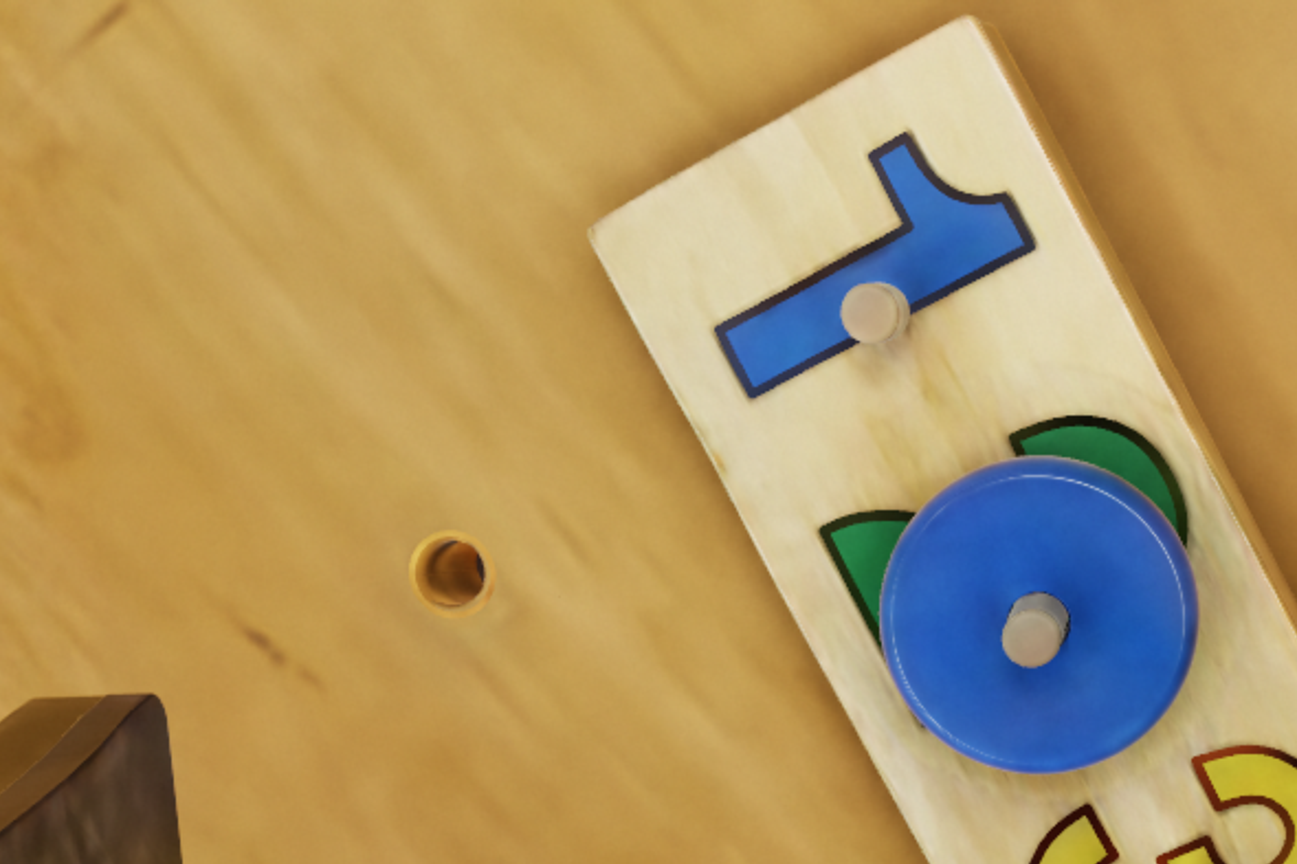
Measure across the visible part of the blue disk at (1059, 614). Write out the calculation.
Actual size ≈ 3.8 cm
Endpoints: (879, 614), (1200, 614)
Size in pixels = 1200 − 879 = 321 px
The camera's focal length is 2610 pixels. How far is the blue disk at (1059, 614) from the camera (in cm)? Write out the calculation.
Distance from the camera = focal length × actual size ÷ size in pixels = 2610 × 3.8 ÷ 321 = 30.9 cm
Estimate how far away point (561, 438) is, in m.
0.331
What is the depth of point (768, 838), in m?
0.339
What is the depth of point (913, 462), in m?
0.316
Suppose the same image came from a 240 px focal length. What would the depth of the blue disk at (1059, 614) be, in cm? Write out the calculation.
Distance from the camera = focal length × actual size ÷ size in pixels = 240 × 3.8 ÷ 321 = 2.8 cm
